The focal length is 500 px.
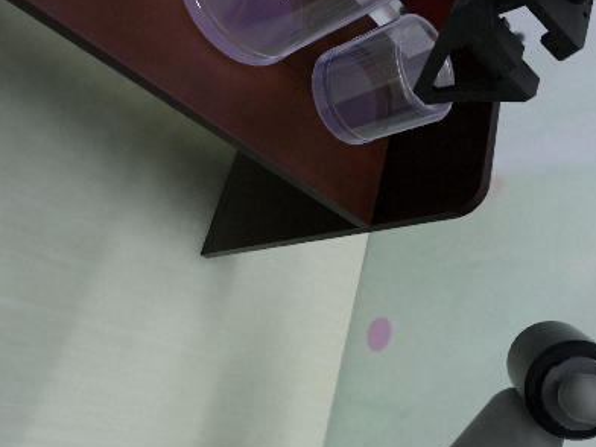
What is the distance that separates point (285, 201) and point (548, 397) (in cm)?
33.1

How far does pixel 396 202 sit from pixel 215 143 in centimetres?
32.4

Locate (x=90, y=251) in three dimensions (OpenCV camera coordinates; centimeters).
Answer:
(-21.1, 2.9, 55.1)

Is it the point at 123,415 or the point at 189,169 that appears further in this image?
the point at 189,169

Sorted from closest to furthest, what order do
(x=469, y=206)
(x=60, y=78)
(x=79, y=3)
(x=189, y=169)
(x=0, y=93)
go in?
1. (x=79, y=3)
2. (x=469, y=206)
3. (x=0, y=93)
4. (x=60, y=78)
5. (x=189, y=169)

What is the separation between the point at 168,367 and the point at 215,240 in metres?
0.153

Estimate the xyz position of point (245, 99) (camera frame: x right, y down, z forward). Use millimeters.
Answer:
(-34, -86, 351)

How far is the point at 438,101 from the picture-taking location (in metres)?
0.318

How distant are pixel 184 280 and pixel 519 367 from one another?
411 mm

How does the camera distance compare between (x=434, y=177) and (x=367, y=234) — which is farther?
(x=367, y=234)

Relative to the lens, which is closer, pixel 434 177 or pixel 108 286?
pixel 434 177

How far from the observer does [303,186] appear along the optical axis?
383mm

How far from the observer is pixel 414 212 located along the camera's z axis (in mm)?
393

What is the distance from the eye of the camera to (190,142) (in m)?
0.641

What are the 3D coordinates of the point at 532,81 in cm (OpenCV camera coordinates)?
(13.5, -8.2, 26.8)

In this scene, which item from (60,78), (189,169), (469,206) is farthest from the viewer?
(189,169)

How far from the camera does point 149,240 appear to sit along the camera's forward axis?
59.3 cm

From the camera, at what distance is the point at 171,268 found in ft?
1.986

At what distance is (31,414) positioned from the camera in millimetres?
501

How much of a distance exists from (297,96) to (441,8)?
5.90 inches

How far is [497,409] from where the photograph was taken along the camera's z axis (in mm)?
313

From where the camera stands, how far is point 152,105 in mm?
614

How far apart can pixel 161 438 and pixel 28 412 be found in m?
0.140
